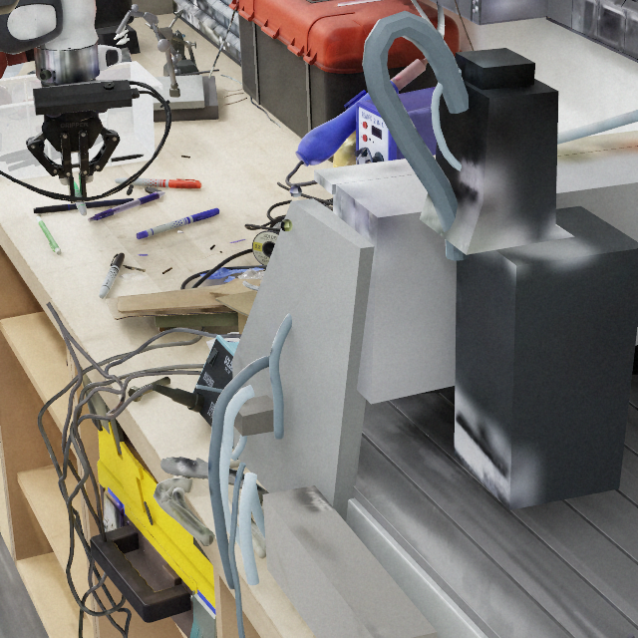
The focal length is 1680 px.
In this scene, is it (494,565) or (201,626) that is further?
(201,626)

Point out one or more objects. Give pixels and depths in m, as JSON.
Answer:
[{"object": "cardboard sheet", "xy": [168, 298], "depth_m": 2.090}, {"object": "blue hot air gun handle", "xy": [321, 150], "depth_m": 2.485}]

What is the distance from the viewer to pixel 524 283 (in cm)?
129.5

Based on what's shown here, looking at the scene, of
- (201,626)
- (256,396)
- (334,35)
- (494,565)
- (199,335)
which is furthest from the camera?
(334,35)

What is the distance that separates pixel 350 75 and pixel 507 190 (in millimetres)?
1325

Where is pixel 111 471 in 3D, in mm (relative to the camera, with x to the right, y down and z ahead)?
(-263, 192, 2121)

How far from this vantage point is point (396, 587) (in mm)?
1388

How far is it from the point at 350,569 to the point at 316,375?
0.182m

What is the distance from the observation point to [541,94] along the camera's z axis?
1234mm

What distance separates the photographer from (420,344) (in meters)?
1.421

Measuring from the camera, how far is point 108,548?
2035 mm

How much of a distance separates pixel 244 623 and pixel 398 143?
73.9 centimetres

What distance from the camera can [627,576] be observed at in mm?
1374

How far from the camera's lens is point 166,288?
2202 mm

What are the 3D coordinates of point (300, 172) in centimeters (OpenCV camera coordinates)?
(-2.8, -22.5, 258.9)

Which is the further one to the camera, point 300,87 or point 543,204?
point 300,87

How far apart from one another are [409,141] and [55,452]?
6.176 ft

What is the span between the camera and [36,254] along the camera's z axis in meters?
2.315
